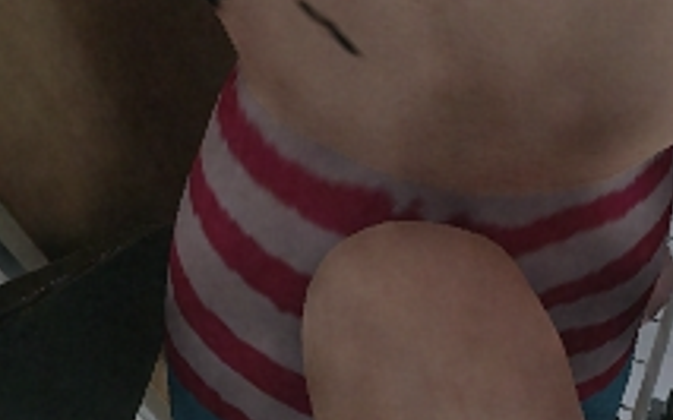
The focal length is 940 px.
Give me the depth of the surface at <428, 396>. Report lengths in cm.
9.0
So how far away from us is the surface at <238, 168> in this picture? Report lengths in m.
0.115
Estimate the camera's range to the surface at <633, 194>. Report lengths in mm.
114
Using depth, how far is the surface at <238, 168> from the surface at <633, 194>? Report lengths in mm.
48
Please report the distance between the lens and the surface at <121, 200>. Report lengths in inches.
5.9
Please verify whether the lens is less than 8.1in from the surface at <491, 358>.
yes
